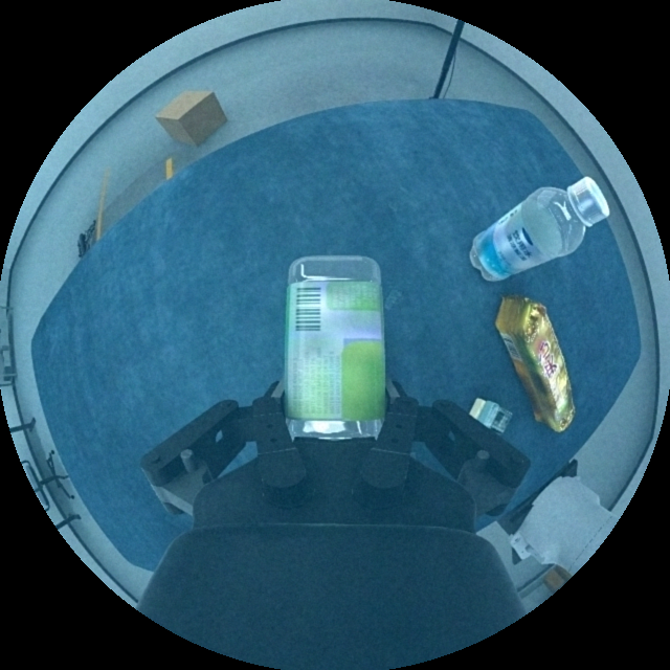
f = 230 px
Calculate the distance from the grey-brown box at (207, 112) to the clear water bottle at (553, 214). In m, please. Reply in plain English. Looks like 1.830m.
From this vantage point, how far off is the grey-brown box at (207, 112) in m? Reply in plain English. It's about 0.851m away.
Guess how far the clear water bottle at (553, 214) is from the lens. In m, please. Reply in plain English. I'd estimate 0.097m.
Along the viewing direction, how far away is the point at (246, 248) in m? Reply in plain English. Looks like 0.231m.
Quick one: depth of the point at (496, 326) in m? Reply in plain English. Depth: 0.221m.
So how much further back is the point at (235, 119) than the point at (296, 176), then in m? Reply in plain English. Roughly 0.799m.
Order the point at (500, 173) and the point at (211, 528) by distance to the camera: which is closest? Reply in plain English. The point at (211, 528) is in front.
Depth estimate for the point at (267, 184), please. In m, please. Reply in plain English. 0.233m, roughly.
